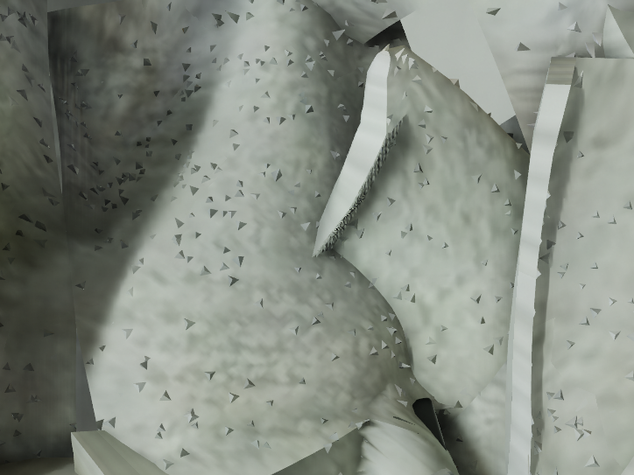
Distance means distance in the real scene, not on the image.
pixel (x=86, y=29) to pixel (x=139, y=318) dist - 0.06 metres
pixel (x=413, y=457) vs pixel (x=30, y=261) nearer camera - pixel (x=413, y=457)
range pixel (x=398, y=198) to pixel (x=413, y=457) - 0.03 metres
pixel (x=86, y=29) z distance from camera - 0.16 metres
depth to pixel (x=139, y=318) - 0.12 metres
